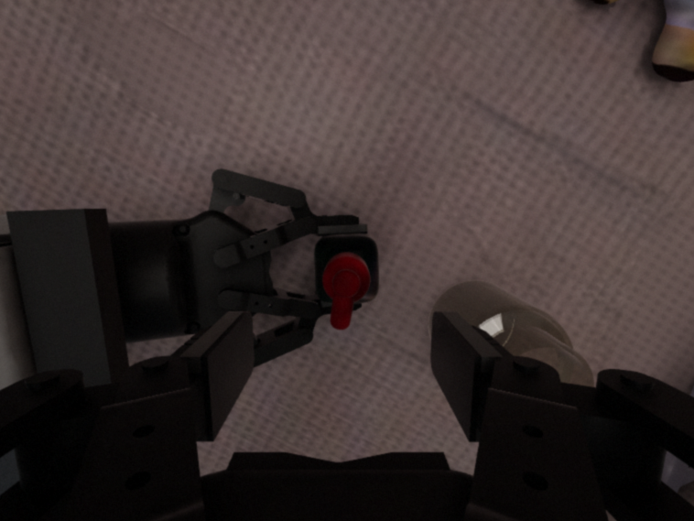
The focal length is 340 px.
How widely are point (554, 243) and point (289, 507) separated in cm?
30.5

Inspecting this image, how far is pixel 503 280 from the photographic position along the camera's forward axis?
0.952ft

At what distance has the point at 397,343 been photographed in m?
0.300

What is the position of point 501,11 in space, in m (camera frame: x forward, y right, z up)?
(0.256, 0.114, 0.185)

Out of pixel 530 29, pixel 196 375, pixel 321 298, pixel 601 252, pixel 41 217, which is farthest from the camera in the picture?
pixel 601 252

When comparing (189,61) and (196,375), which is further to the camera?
(189,61)

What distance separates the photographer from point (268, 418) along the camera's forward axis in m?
0.312

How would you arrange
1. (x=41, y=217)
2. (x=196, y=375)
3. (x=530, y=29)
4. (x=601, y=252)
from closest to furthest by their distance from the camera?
(x=196, y=375), (x=41, y=217), (x=530, y=29), (x=601, y=252)

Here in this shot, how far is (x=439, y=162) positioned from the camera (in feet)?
0.899

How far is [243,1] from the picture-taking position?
25.5cm

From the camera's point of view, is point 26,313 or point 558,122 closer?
point 26,313

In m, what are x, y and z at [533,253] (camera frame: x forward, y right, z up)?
(0.286, 0.155, 0.006)

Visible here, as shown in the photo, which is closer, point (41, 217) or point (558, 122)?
point (41, 217)

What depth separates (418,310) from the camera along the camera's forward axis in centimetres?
29.5

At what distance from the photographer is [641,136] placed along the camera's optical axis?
0.889 feet

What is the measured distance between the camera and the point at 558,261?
11.32 inches

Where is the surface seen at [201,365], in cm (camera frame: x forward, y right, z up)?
(8.0, -3.4, -2.5)

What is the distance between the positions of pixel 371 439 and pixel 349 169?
240 mm

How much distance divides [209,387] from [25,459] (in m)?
0.033

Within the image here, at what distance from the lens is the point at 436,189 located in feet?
0.911

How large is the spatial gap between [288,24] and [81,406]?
0.919 ft

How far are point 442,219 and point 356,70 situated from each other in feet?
0.438

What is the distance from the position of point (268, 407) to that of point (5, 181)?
286 mm
